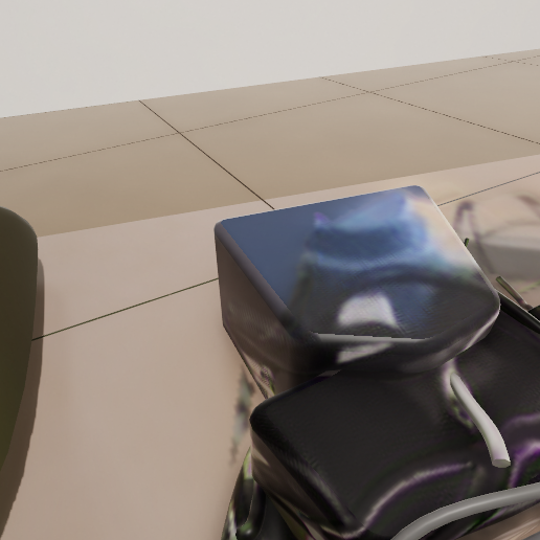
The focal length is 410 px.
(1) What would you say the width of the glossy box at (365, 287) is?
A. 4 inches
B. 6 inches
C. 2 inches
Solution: B
